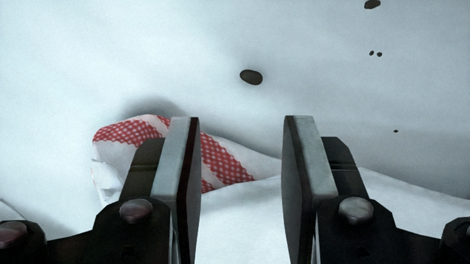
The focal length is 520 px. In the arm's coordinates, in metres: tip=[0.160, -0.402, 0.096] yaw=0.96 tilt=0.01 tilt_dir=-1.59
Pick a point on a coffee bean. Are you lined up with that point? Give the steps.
Coffee bean: pixel (254, 77)
Spot straight below the gripper: (240, 63)
Error right in the picture ≈ 0.004 m
Error up in the picture ≈ -0.004 m
Picture right, in the arm's axes = (cos(yaw), sin(yaw)) = (cos(0.96), sin(0.96)) = (0.574, 0.819)
Picture up, in the arm's axes = (-sin(yaw), cos(yaw)) = (-0.819, 0.574)
Move = error right × picture right + error up × picture up = 0.004 × (0.574, 0.819) + (-0.004) × (-0.819, 0.574) = (0.006, 0.001) m
Goal = tip + move = (0.160, -0.402) + (0.006, 0.001) = (0.166, -0.401) m
Length of the move = √(0.006² + 0.001²) = 0.006 m
Lined up (within 0.02 m)? 0.006 < 0.02, so yes
